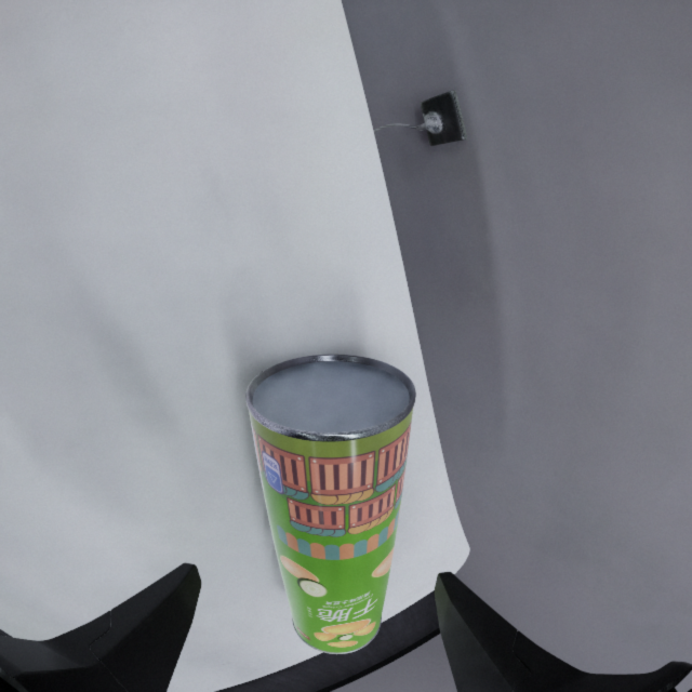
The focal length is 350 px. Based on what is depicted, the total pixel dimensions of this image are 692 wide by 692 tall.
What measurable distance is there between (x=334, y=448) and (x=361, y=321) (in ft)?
0.268

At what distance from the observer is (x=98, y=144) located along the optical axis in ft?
0.315

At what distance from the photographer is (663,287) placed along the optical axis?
279 mm

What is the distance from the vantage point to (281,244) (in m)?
0.145

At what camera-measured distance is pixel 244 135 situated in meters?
0.122

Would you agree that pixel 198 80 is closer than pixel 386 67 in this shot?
Yes

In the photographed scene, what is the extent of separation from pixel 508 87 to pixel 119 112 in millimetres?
475

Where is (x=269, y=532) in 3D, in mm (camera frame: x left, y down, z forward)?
(49, 120, 196)

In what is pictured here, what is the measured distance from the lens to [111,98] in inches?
3.58

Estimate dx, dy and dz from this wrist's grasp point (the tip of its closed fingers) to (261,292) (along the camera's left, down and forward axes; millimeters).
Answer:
(28, -100, 58)

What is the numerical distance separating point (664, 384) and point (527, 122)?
0.391 meters

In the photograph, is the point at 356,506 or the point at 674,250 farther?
the point at 674,250

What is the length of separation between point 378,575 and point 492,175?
1.738 feet

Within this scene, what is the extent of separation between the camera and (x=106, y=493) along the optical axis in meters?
0.141

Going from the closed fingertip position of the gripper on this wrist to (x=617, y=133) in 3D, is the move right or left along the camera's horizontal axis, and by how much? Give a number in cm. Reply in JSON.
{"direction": "right", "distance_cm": 31.4}

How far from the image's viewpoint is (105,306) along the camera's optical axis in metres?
0.119

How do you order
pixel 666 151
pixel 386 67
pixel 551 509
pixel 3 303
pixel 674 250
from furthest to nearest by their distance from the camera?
pixel 551 509
pixel 386 67
pixel 674 250
pixel 666 151
pixel 3 303

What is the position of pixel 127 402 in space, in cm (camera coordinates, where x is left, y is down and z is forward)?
(10.0, 2.6, 13.5)

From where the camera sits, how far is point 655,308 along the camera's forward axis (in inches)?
11.73

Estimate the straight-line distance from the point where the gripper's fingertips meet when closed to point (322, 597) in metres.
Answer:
0.075

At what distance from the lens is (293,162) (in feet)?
0.441

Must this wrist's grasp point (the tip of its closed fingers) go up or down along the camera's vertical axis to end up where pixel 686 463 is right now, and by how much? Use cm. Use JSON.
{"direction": "down", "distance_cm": 8.6}

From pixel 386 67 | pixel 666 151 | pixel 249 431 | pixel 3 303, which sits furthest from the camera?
pixel 386 67

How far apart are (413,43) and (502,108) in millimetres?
222

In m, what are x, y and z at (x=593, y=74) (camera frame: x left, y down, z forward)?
(-0.279, -0.307, 0.231)

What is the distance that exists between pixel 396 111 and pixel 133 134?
2.052 feet
